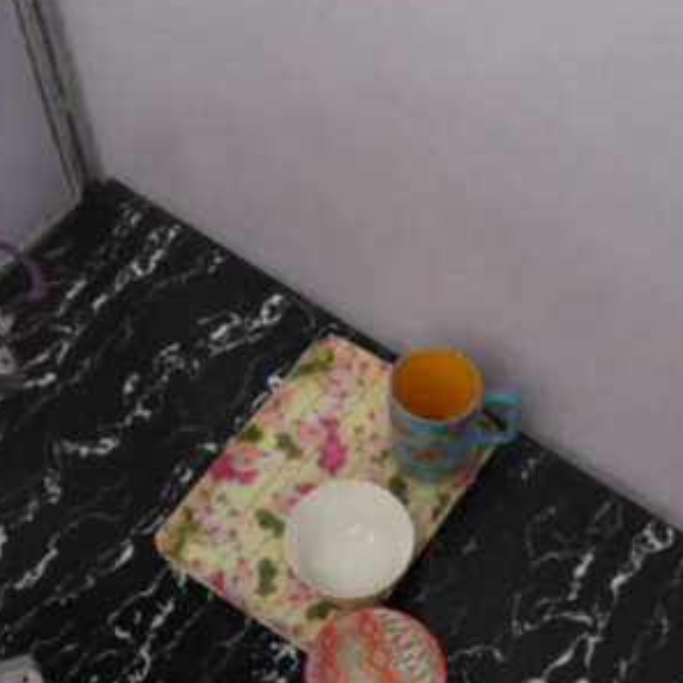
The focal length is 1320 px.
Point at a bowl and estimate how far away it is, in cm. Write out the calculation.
Position in the image: (354, 561)
Endpoints: (303, 585), (394, 494)
Span in the image = √((394 − 303)² + (585 − 494)²) = 129 px
Real span ≈ 11.9 cm
Depth = focal length × real span ÷ span in the image = 1320 × 11.9 ÷ 129 = 121.8 cm
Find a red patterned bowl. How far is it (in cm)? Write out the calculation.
Position in the image: (361, 677)
Endpoints: (304, 674), (445, 674)
Span in the image = 445 − 304 = 141 px
Real span ≈ 11.8 cm
Depth = focal length × real span ÷ span in the image = 1320 × 11.8 ÷ 141 = 110.5 cm
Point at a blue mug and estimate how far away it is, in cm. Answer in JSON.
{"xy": [430, 381], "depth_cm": 125.0}
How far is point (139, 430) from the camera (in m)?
1.323
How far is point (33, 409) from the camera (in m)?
1.348
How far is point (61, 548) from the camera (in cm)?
125.6
